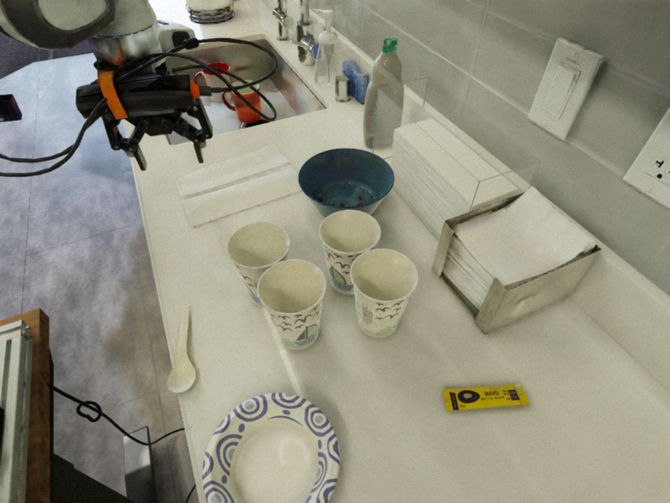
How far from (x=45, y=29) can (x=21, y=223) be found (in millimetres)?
2050

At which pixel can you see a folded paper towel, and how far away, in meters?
(253, 184), 0.817 meters

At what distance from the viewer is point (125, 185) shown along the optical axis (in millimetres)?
2201

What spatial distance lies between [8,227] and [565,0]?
95.20 inches

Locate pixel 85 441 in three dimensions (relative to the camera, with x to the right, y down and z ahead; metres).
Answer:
(-0.814, 0.620, 1.313)

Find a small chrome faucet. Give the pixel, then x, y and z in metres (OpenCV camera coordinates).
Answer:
(279, 11), at (-0.175, -0.761, 1.278)

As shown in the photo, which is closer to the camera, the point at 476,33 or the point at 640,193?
the point at 640,193

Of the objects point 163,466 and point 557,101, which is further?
point 163,466

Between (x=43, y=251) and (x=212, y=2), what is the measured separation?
4.456 ft

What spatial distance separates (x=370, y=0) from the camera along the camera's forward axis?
0.914 metres

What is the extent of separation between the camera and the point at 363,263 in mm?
557

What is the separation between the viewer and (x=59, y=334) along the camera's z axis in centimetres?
158.1

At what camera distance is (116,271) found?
1.793m

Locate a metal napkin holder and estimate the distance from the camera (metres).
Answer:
[550,283], 0.556 metres

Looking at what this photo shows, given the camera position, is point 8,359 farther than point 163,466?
No

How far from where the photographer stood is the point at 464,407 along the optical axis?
51.4 centimetres

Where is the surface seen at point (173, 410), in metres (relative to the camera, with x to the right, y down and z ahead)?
(-0.552, 0.543, 1.378)

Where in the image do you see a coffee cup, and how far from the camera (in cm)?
[342, 232], 63.0 cm

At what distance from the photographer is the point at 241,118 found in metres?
1.287

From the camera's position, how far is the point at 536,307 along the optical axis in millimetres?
604

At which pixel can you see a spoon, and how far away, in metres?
(181, 371), 0.554 metres

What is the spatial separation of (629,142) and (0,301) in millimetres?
2159
